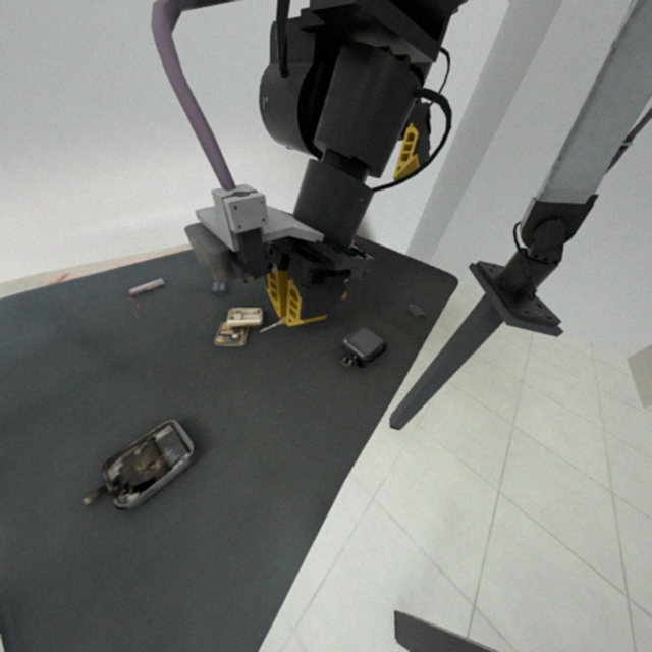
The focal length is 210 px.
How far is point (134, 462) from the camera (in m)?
0.146
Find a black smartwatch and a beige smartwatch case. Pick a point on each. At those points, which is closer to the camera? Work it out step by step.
Black smartwatch: at (360, 352), depth ≈ 23.2 cm
Beige smartwatch case: at (238, 315), depth ≈ 27.0 cm
Depths: 23.2 < 27.0
Answer: black smartwatch
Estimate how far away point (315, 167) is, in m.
0.152
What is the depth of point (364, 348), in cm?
23.7
